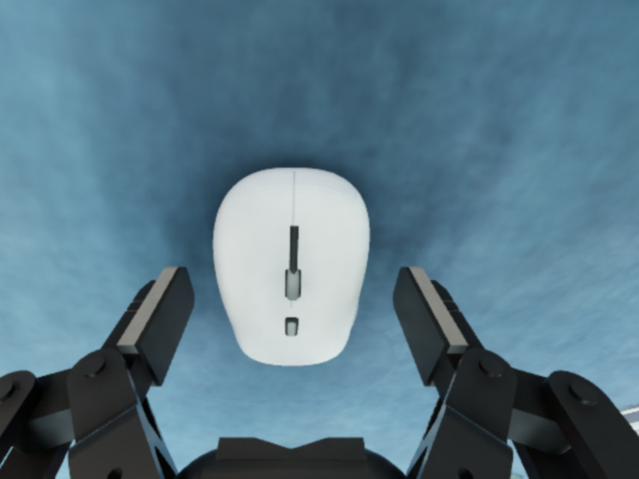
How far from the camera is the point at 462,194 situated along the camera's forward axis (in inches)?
4.44

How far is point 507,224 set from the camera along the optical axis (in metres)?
0.122

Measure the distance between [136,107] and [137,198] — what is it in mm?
34

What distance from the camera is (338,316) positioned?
0.101m

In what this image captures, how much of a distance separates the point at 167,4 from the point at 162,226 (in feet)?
0.247

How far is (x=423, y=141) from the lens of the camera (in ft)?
0.329

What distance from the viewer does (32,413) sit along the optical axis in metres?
0.059

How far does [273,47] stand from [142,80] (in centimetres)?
4.3

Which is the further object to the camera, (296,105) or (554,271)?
(554,271)

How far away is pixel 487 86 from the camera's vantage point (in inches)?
3.64

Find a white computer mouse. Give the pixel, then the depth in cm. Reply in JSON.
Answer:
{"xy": [296, 235], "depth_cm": 8.9}

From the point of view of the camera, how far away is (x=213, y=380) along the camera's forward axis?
17.4 centimetres

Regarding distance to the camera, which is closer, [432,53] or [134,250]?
[432,53]

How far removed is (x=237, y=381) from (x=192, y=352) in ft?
0.128

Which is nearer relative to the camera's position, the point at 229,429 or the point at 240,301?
the point at 240,301

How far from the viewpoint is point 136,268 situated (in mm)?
121

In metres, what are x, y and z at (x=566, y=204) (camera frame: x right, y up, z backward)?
(0.098, 0.014, -0.119)

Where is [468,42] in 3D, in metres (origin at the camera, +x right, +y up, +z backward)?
(0.043, 0.058, -0.085)
